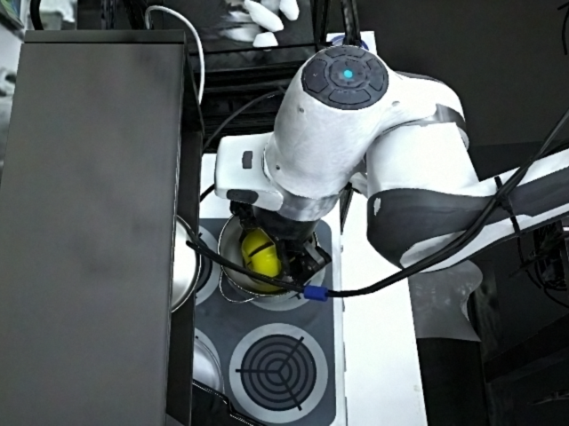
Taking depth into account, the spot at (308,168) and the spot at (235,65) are 500 millimetres apart.
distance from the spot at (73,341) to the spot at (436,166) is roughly 322 millimetres
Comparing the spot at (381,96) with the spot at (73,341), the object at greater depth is the spot at (381,96).
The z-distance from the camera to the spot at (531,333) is 2307 millimetres.
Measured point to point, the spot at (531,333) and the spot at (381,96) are 1910 millimetres apart.
